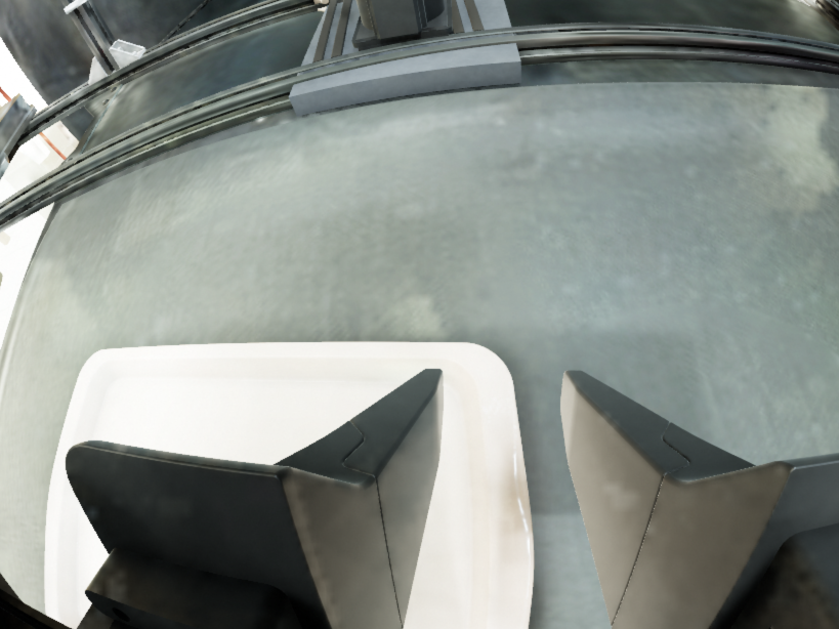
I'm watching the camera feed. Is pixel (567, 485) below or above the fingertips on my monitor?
below
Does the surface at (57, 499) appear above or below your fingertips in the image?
below
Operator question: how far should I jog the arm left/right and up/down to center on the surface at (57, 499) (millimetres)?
208 millimeters to the left, then 74 millimeters down
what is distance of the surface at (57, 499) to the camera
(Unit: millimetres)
147 millimeters
